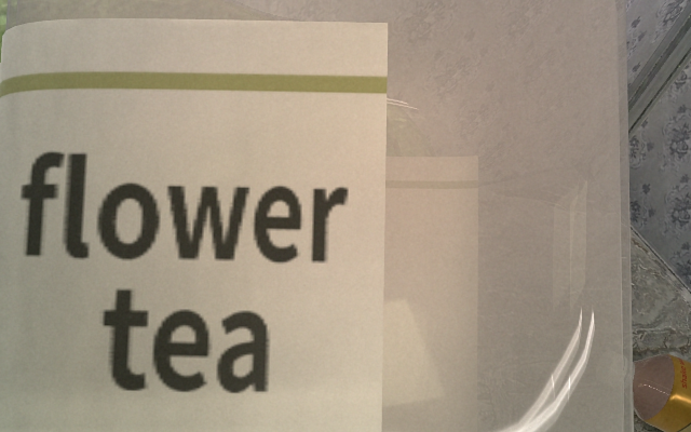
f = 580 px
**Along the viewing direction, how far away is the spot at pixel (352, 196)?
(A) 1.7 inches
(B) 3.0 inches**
(A) 1.7 inches

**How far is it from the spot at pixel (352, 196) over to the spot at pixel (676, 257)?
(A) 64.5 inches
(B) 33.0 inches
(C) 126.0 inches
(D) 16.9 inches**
(B) 33.0 inches

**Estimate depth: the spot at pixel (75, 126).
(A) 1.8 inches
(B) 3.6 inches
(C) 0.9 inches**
(A) 1.8 inches

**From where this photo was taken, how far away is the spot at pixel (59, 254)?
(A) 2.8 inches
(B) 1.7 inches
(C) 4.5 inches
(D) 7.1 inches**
(B) 1.7 inches

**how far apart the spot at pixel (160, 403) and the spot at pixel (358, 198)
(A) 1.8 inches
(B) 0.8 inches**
(B) 0.8 inches

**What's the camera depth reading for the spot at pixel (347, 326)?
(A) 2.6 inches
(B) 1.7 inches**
(B) 1.7 inches

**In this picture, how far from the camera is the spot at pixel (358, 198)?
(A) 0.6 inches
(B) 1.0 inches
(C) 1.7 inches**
(C) 1.7 inches

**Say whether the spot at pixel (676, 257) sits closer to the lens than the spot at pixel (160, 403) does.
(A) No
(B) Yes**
(A) No

